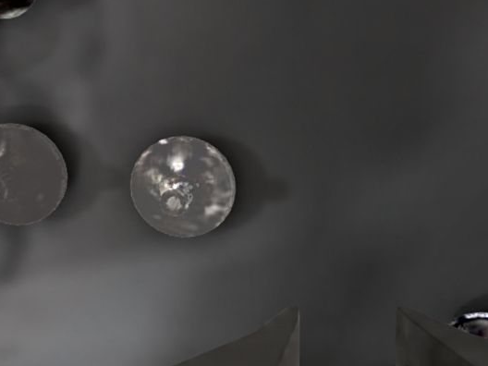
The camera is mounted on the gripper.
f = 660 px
- Am I right that the knob at column 198, row 195 is wider than 60 mm? Yes or no?
- no
- Find the distance between the knob at column 198, row 195 and the camera. Use a full sentence.
- In this image, the depth of the knob at column 198, row 195 is roughly 186 mm.
